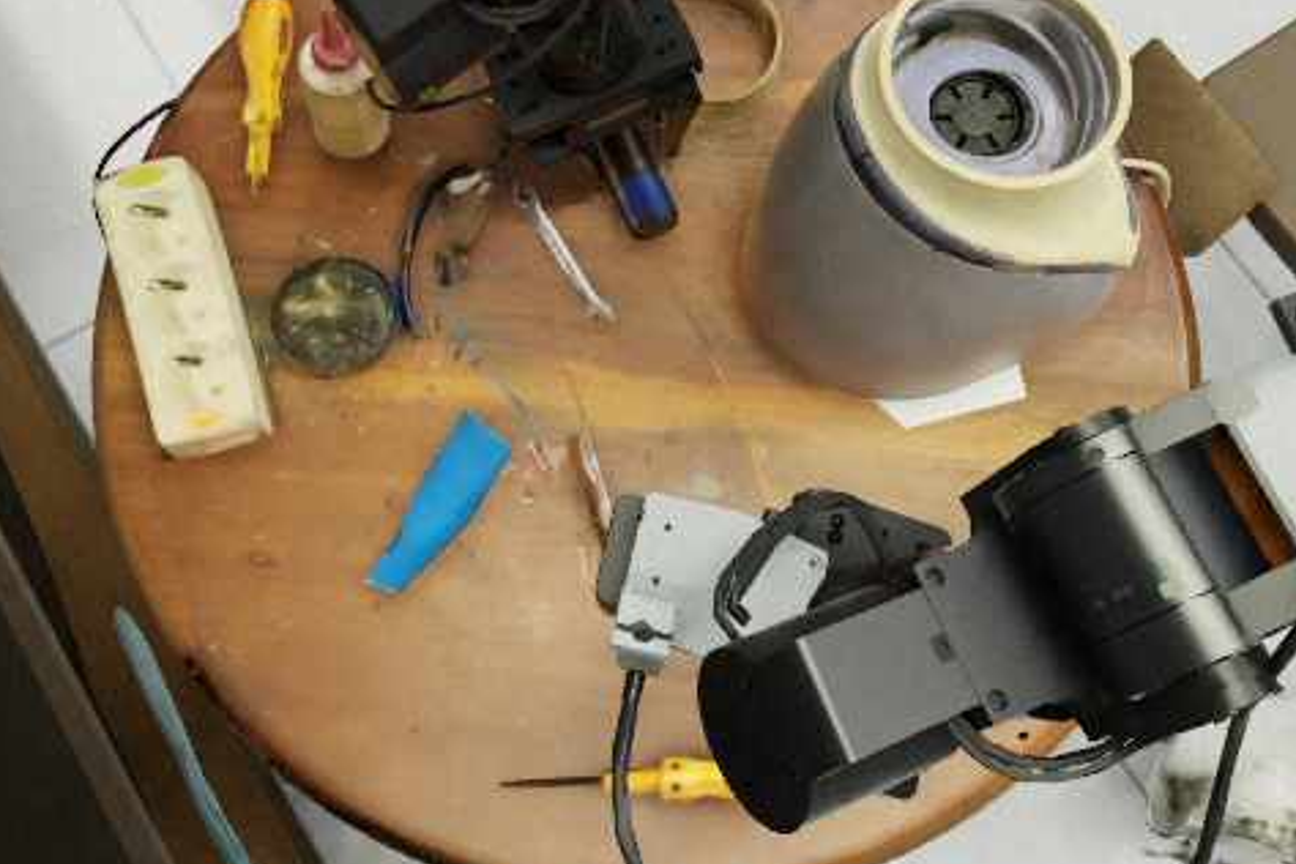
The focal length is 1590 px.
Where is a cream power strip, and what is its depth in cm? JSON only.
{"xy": [209, 329], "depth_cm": 82.0}
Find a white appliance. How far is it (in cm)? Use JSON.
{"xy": [1267, 799], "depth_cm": 131.4}
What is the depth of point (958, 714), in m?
0.45
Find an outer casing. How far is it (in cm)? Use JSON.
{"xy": [1059, 200], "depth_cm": 69.0}
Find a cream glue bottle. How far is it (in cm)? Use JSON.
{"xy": [332, 105], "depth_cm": 83.1}
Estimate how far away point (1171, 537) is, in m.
0.42
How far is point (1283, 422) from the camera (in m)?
0.42
